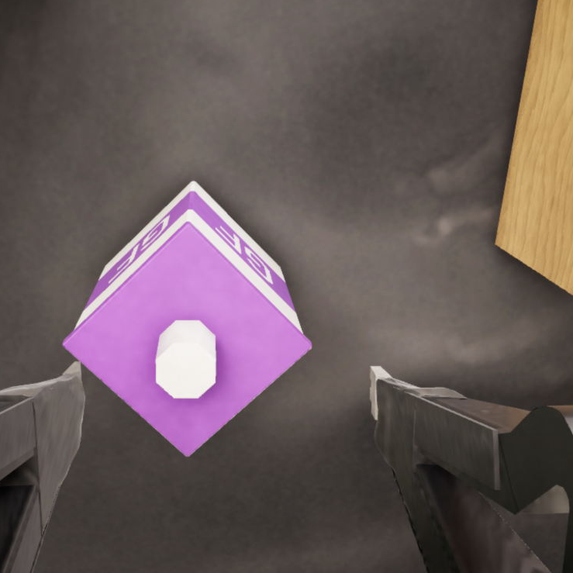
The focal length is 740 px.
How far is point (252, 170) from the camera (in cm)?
28.6
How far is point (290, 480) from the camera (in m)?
0.325
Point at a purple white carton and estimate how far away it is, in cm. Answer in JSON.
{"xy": [190, 371], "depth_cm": 19.8}
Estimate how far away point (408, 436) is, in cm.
13.3
